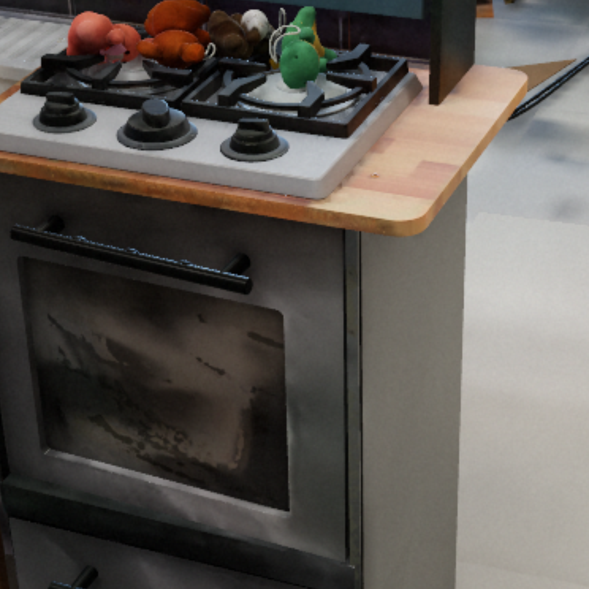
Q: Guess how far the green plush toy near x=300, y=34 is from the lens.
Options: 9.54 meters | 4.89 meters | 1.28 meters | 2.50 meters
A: 1.28 meters
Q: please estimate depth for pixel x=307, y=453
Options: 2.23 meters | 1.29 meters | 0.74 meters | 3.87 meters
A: 1.29 meters
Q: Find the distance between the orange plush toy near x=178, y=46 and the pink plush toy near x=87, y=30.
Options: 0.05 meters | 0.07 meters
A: 0.07 meters
